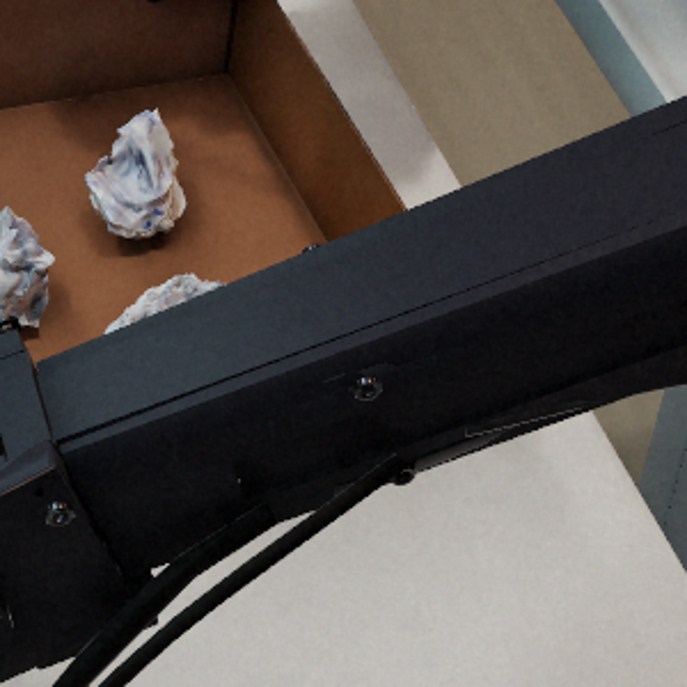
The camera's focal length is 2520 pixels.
Depth comparison between the spot at 534,662 and the spot at 248,136: which is farther?

The spot at 248,136, by depth.

Depth comparison between the spot at 269,257 and the spot at 463,81: which is farther?

The spot at 463,81, by depth.

Depth comparison between the spot at 145,342 and the spot at 520,617: which is farther?

The spot at 520,617, by depth.

i need the depth for the white paper ball at 140,161

Roughly 90.7 centimeters from the viewpoint.

